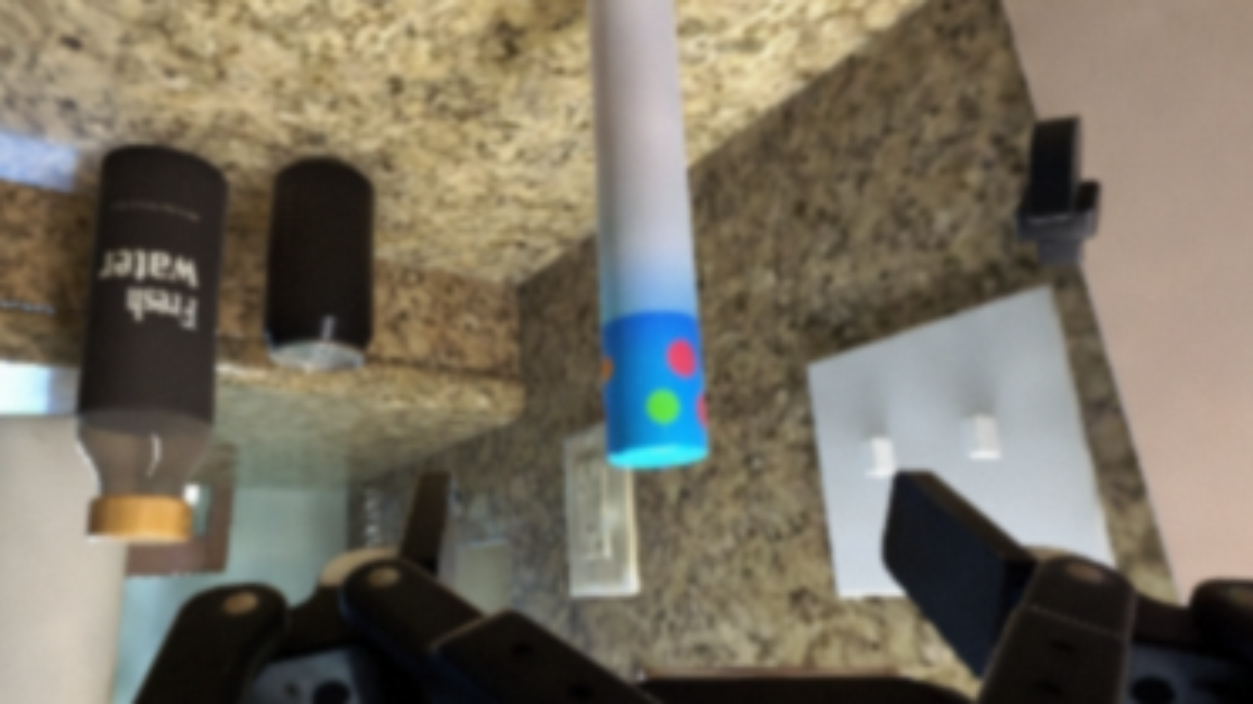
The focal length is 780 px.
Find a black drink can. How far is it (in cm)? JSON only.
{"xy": [331, 321], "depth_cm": 44.3}
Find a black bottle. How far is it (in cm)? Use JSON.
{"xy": [183, 240], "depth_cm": 44.8}
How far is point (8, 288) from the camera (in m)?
0.475
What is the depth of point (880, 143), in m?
0.378
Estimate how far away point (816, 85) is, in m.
0.416
